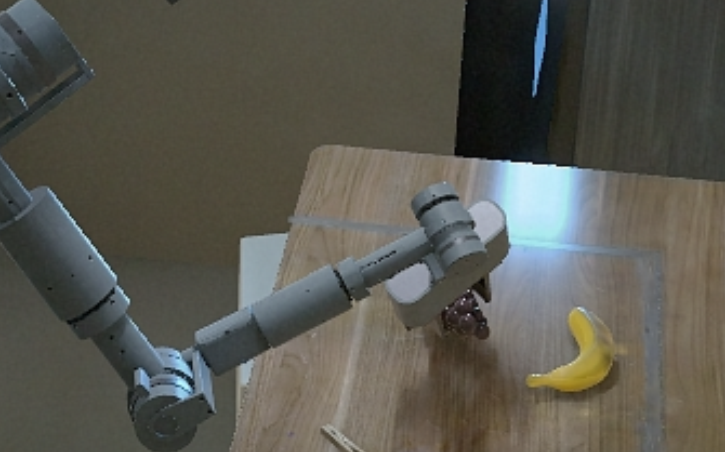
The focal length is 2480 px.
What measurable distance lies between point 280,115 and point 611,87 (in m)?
0.621

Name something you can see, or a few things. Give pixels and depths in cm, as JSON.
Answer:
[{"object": "yellow toy banana", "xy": [568, 379], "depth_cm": 286.2}]

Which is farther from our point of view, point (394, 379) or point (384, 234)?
point (384, 234)

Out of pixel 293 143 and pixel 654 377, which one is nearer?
pixel 654 377

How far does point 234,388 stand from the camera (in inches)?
174.55

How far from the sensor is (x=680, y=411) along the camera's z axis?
285.7 centimetres

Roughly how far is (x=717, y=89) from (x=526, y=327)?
5.617 feet

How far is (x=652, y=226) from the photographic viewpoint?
3237 millimetres

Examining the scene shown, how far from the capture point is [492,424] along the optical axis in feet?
9.234

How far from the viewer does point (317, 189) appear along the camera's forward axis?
10.760 feet

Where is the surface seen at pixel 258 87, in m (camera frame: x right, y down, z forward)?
(-0.193, -0.258, 4.611)

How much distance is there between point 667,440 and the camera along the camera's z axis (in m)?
2.805

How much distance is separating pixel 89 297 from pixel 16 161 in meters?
2.263

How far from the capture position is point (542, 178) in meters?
3.336

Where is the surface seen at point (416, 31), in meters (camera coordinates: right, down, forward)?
(0.099, -0.355, 4.524)

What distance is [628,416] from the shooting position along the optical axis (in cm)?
284.3

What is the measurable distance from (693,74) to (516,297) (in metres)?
1.635
